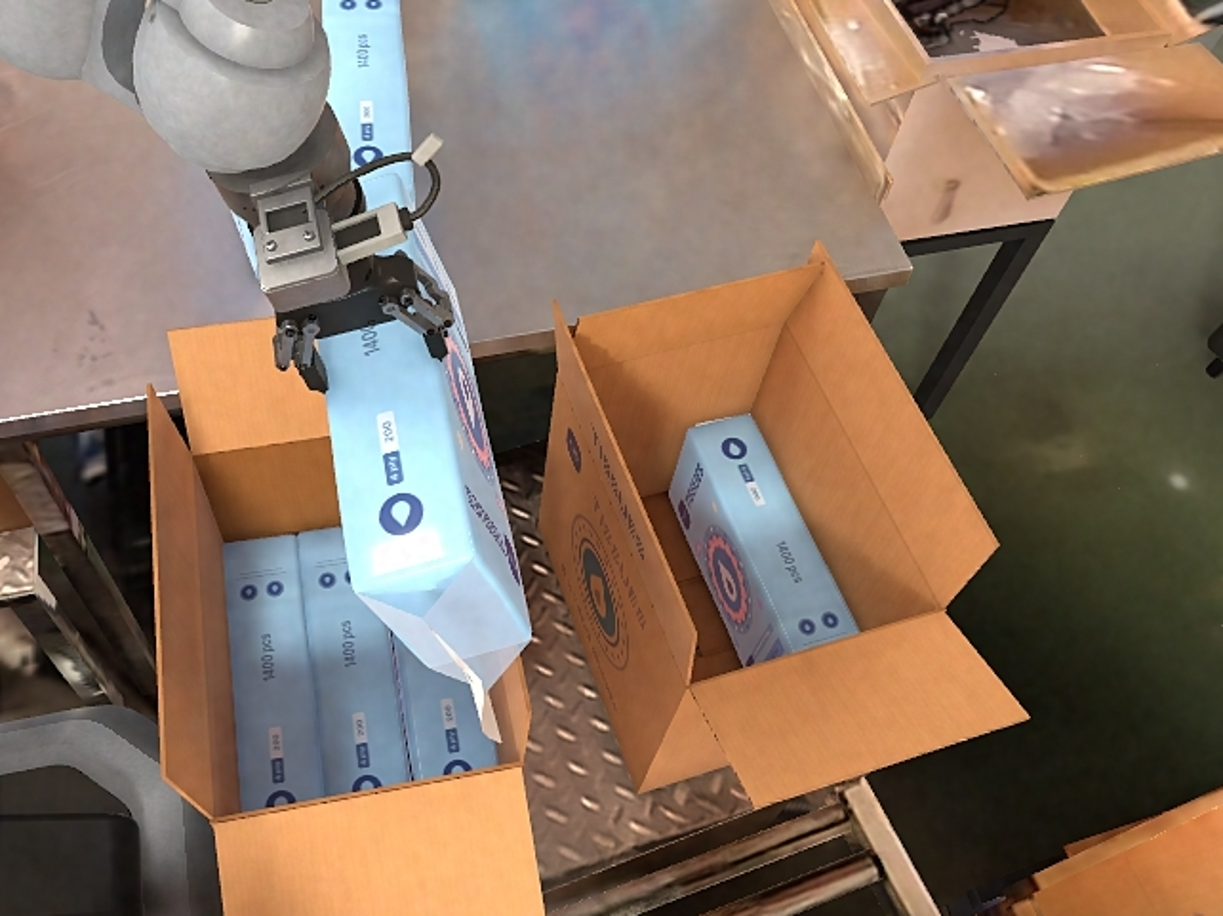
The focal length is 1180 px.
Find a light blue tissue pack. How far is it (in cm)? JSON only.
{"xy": [296, 768], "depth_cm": 115.9}
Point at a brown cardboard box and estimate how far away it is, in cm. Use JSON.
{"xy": [888, 577], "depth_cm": 118.3}
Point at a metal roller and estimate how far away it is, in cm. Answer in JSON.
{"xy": [768, 907], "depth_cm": 127.2}
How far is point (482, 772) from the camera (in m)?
0.995
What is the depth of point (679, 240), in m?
1.342
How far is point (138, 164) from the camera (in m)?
1.364
